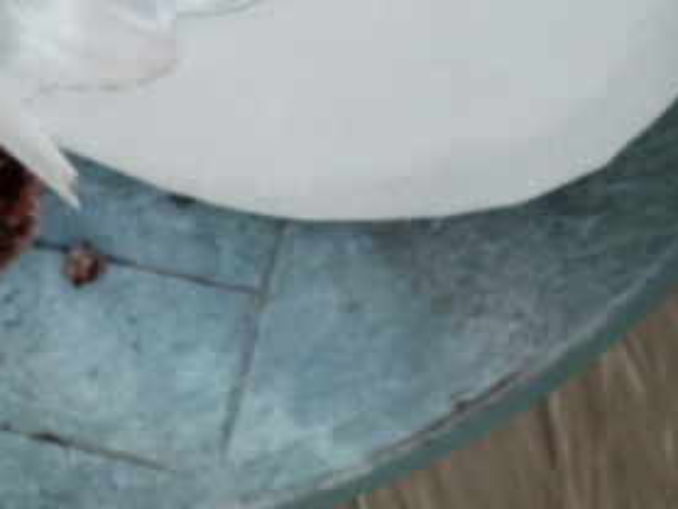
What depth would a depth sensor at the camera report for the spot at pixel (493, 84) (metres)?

1.69

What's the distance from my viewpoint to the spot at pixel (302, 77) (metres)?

1.65

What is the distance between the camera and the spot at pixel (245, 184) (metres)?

1.71

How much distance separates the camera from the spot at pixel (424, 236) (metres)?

1.89

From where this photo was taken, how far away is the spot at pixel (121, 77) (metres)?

1.66

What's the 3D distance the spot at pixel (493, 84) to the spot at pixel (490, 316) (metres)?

0.21

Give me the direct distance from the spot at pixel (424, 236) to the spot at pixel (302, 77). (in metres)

0.25

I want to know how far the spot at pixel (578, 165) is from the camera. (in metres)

1.80

